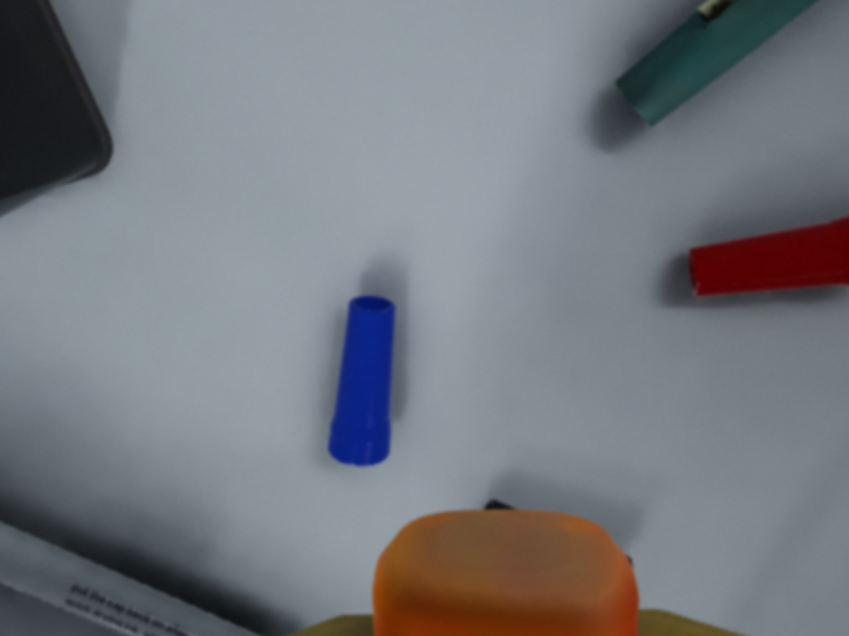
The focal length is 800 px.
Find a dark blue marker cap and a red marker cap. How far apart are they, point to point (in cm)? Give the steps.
Dark blue marker cap: at (367, 415), depth ≈ 17.0 cm
Red marker cap: at (792, 250), depth ≈ 15.0 cm
Offset in the image plane ≈ 8.8 cm
Depth offset = 17.0 − 15.0 = 2.0 cm
Straight-line distance = √(offset in the image plane² + depth offset²) = √(8.8² + 2.0²) = 9.0 cm
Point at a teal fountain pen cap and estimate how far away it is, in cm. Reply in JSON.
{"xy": [669, 81], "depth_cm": 14.0}
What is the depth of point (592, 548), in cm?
7.2
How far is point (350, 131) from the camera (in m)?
0.160
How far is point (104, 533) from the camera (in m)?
0.204
